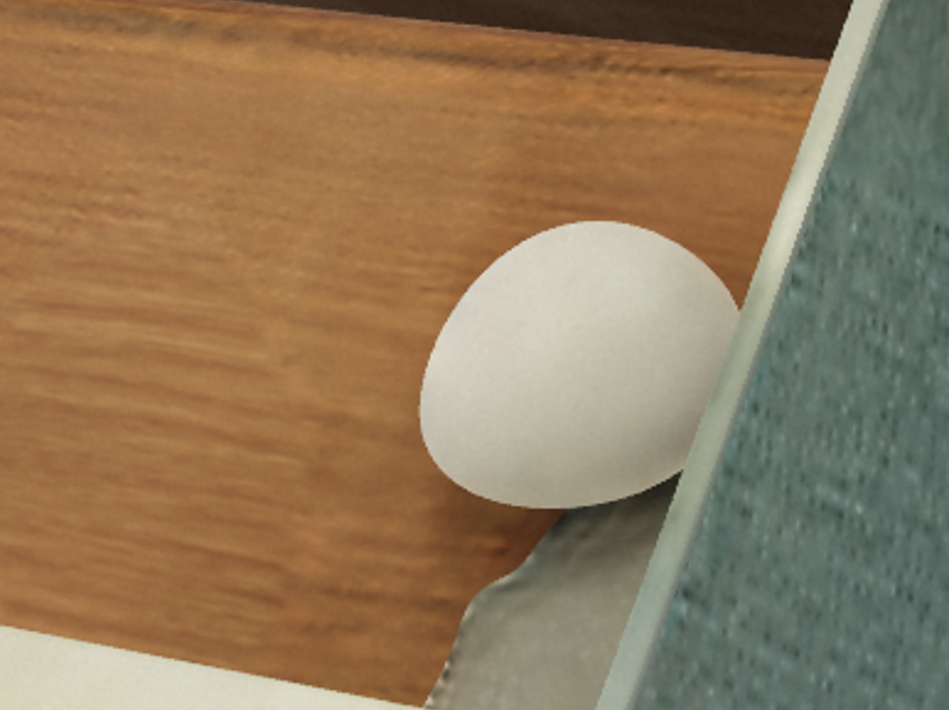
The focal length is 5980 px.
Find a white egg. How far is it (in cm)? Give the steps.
Location: (566, 382)
Edges: (523, 505), (625, 223)
Size in pixels = √((625 - 523)² + (505 - 223)²) = 300 px
Physical size ≈ 4.9 cm
Distance = focal length · physical size / size in pixels = 5980 · 4.9 / 300 = 97.7 cm
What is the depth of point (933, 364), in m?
0.87
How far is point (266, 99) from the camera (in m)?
1.06
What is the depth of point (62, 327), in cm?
106.1
